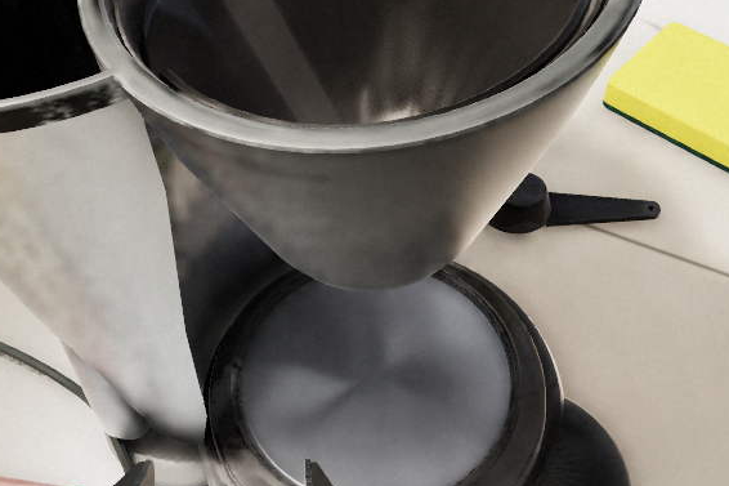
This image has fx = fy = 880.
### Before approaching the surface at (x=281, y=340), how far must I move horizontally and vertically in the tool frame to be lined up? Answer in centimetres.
right: 0.6 centimetres / down: 9.5 centimetres

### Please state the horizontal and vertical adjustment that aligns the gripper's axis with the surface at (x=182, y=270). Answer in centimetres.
left: 3.5 centimetres / down: 3.3 centimetres

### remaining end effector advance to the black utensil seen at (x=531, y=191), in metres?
about 0.353 metres

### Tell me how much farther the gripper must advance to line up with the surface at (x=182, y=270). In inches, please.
about 8.3 inches

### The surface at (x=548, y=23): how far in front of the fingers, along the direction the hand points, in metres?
about 0.121 metres

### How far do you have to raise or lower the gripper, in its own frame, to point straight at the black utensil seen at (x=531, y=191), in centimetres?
down: 3.5 centimetres

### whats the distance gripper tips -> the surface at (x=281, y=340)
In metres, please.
about 0.294 metres

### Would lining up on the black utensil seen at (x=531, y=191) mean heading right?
yes

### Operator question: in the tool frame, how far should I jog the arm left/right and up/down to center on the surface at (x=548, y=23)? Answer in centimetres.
right: 8.5 centimetres / up: 7.2 centimetres

